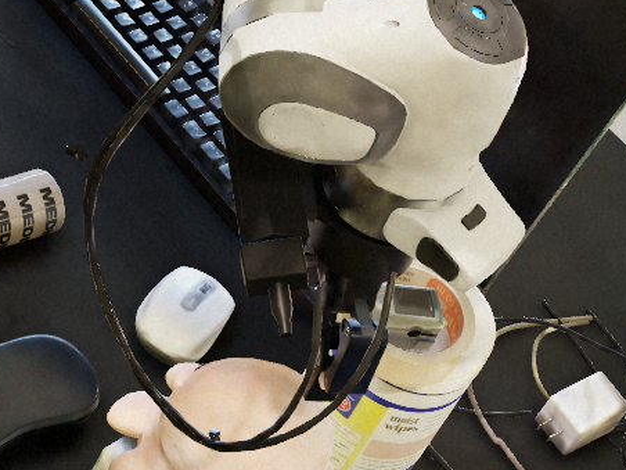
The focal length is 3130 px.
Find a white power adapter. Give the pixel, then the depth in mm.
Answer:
(583, 402), 2503 mm

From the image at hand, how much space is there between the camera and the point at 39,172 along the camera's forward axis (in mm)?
2432

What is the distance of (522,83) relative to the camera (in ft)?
7.759

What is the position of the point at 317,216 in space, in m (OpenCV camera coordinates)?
(0.003, -0.011, 1.964)

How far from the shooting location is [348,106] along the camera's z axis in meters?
1.841

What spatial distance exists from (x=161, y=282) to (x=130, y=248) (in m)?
0.057

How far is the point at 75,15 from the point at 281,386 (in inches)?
21.98

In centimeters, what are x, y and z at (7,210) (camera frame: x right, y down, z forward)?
(-23.4, -1.9, 239.7)

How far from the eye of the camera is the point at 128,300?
8.027 feet

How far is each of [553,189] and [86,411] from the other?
1.285ft

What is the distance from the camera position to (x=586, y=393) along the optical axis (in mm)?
2510

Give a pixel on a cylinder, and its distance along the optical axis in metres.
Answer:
[17, 207], 2.402 metres

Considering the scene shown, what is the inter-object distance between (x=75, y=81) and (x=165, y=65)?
75 millimetres

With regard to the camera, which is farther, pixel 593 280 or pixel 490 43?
pixel 593 280

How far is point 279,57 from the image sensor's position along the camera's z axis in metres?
1.835

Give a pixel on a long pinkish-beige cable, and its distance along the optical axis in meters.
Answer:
(520, 469), 2.479 meters

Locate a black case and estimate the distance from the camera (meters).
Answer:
[33, 388], 2.303 meters

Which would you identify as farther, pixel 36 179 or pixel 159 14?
pixel 159 14

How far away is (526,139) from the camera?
2.379 meters

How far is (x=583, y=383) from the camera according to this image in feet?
8.254

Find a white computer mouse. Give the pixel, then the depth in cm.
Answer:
(193, 308), 241.9 cm

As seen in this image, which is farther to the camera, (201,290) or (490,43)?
(201,290)
